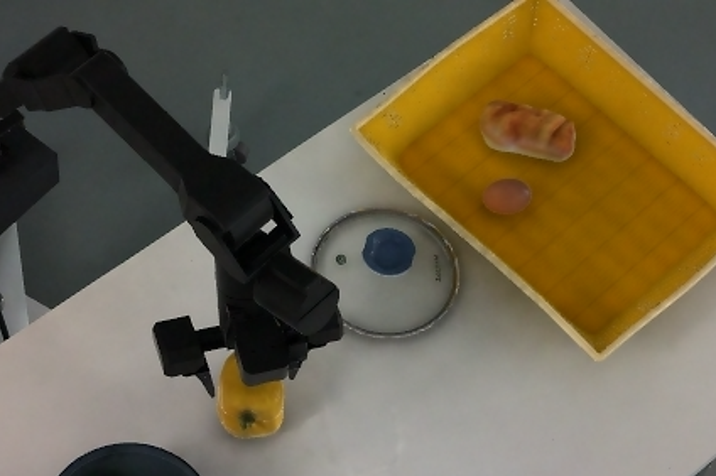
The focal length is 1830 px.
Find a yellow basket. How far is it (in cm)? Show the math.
Position in the image: (578, 238)
Edges: (439, 52), (695, 284)
Apparent span = √((695 - 439)² + (284 - 52)²) = 345 px
Real span ≈ 41.6 cm
Depth = focal length × real span / apparent span = 1830 × 41.6 / 345 = 220.7 cm
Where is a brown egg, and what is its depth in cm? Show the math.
Position in the image: (512, 200)
Edges: (483, 196), (531, 196)
Apparent span = 531 - 483 = 48 px
Real span ≈ 5.6 cm
Depth = focal length × real span / apparent span = 1830 × 5.6 / 48 = 213.5 cm
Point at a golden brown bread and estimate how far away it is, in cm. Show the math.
Position in the image: (504, 124)
Edges: (479, 121), (575, 140)
Apparent span = √((575 - 479)² + (140 - 121)²) = 98 px
Real span ≈ 11.9 cm
Depth = focal length × real span / apparent span = 1830 × 11.9 / 98 = 222.2 cm
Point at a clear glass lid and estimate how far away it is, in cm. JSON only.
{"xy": [421, 275], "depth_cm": 208.9}
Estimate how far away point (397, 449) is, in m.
2.009
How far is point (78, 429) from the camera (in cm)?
197.7
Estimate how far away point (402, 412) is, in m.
2.031
